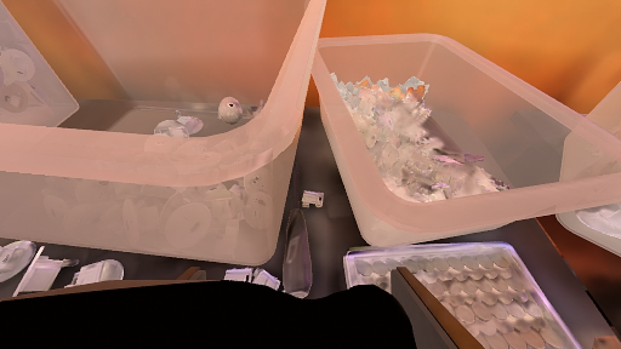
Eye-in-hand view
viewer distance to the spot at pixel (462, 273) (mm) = 150
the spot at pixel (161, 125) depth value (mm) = 220
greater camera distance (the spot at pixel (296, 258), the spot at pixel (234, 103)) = spot at pixel (234, 103)
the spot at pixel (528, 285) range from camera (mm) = 143
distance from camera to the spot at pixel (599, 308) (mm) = 220
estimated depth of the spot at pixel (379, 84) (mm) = 252
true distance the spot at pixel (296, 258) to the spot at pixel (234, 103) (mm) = 210
